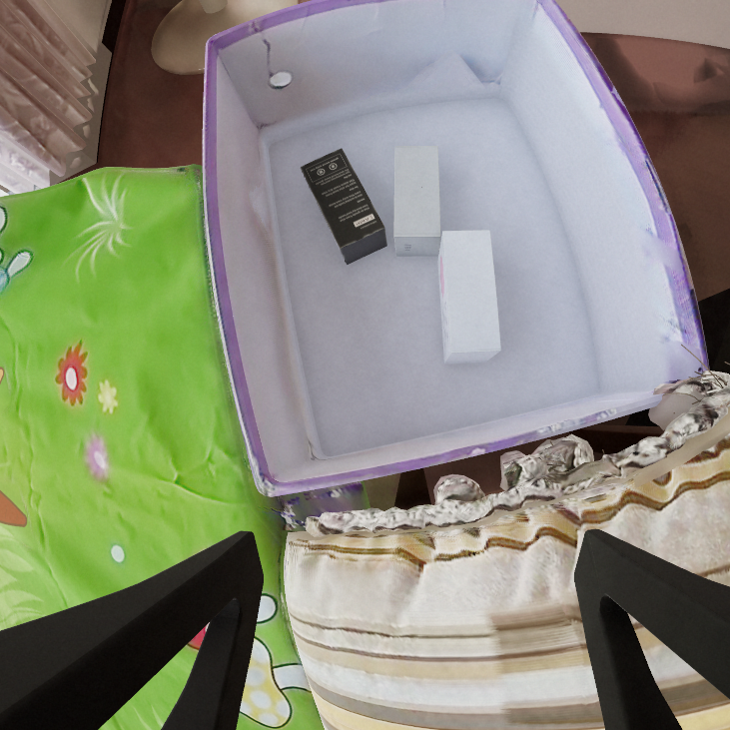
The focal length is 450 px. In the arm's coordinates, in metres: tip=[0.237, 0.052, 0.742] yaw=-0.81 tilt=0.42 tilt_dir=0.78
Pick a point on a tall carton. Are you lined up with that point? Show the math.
Tall carton: at (420, 206)
Spot straight below the gripper: (413, 432)
Error right in the picture ~ 0.005 m
Error up in the picture ~ 0.184 m
Picture right, in the arm's axes = (cos(yaw), sin(yaw)) = (cos(-0.81), sin(-0.81)) = (0.689, -0.724)
Picture up, in the arm's axes = (-sin(yaw), cos(yaw)) = (0.724, 0.689)
Move = error right * picture right + error up * picture up = 0.005 * (0.689, -0.724) + 0.184 * (0.724, 0.689) = (0.137, 0.123) m
New position = tip + move = (0.237, 0.052) + (0.137, 0.123) = (0.374, 0.175) m
Distance to move = sqrt(0.137**2 + 0.123**2) = 0.184 m
Lined up (within 0.02 m)? 0.184 >= 0.02, so no
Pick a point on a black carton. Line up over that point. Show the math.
Black carton: at (338, 210)
Spot straight below the gripper: (413, 432)
Error right in the picture ~ -0.058 m
Error up in the picture ~ 0.185 m
Picture right, in the arm's axes = (cos(yaw), sin(yaw)) = (cos(-0.81), sin(-0.81)) = (0.689, -0.724)
Picture up, in the arm's axes = (-sin(yaw), cos(yaw)) = (0.724, 0.689)
Move = error right * picture right + error up * picture up = -0.058 * (0.689, -0.724) + 0.185 * (0.724, 0.689) = (0.094, 0.169) m
New position = tip + move = (0.237, 0.052) + (0.094, 0.169) = (0.331, 0.221) m
Distance to move = sqrt(0.094**2 + 0.169**2) = 0.193 m
Lined up before moving (within 0.02 m)? 0.193 >= 0.02, so no
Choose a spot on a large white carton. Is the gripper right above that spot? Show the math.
Large white carton: at (473, 272)
Spot straight below the gripper: (413, 432)
Error right in the picture ~ 0.039 m
Error up in the picture ~ 0.125 m
Picture right, in the arm's axes = (cos(yaw), sin(yaw)) = (cos(-0.81), sin(-0.81)) = (0.689, -0.724)
Picture up, in the arm's axes = (-sin(yaw), cos(yaw)) = (0.724, 0.689)
Move = error right * picture right + error up * picture up = 0.039 * (0.689, -0.724) + 0.125 * (0.724, 0.689) = (0.117, 0.058) m
New position = tip + move = (0.237, 0.052) + (0.117, 0.058) = (0.354, 0.110) m
Distance to move = sqrt(0.117**2 + 0.058**2) = 0.131 m
Lined up (within 0.02 m)? 0.131 >= 0.02, so no
